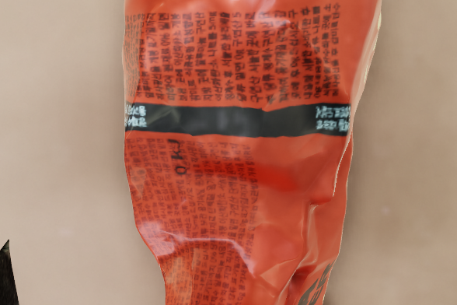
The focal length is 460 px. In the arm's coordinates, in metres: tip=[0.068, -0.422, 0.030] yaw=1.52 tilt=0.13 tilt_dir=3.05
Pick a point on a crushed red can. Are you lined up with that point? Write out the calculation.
Crushed red can: at (218, 56)
Going straight down, the gripper lands at: (264, 239)
Offset right in the image ≈ -0.011 m
Offset up in the image ≈ 0.039 m
Image right, in the arm's axes = (cos(yaw), sin(yaw)) = (cos(1.52), sin(1.52)) = (0.051, 0.999)
Image up, in the arm's axes = (-sin(yaw), cos(yaw)) = (-0.999, 0.051)
Move = offset right · image right + offset up · image up = -0.011 · (0.051, 0.999) + 0.039 · (-0.999, 0.051) = (-0.040, -0.009) m
Target = tip + move = (0.068, -0.422) + (-0.040, -0.009) = (0.028, -0.431) m
Distance to move = √((-0.040)² + (-0.009)²) = 0.041 m
Lined up (within 0.02 m)? 0.041 ≥ 0.02, so no
